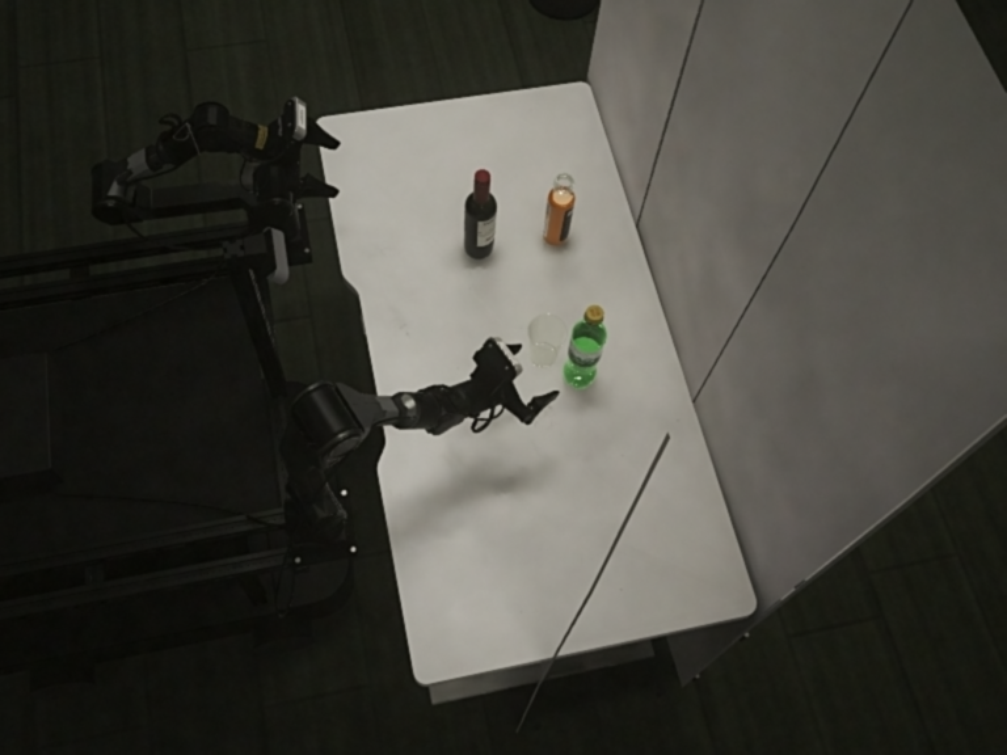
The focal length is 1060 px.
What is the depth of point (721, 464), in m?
1.89
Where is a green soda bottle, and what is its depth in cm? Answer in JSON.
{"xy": [578, 368], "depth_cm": 190.4}
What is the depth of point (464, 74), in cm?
327.1
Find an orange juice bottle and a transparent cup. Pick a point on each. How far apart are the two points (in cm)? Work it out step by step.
Orange juice bottle: at (560, 211), depth ≈ 200.8 cm
Transparent cup: at (546, 350), depth ≈ 191.4 cm
Gap across the image ≈ 26.9 cm
Depth gap = 200.8 - 191.4 = 9.4 cm
Distance = √(gap across the image² + depth gap²) = √(26.9² + 9.4²) = 28.5 cm
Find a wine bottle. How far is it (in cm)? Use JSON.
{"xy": [479, 248], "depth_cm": 205.3}
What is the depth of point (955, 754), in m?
2.45
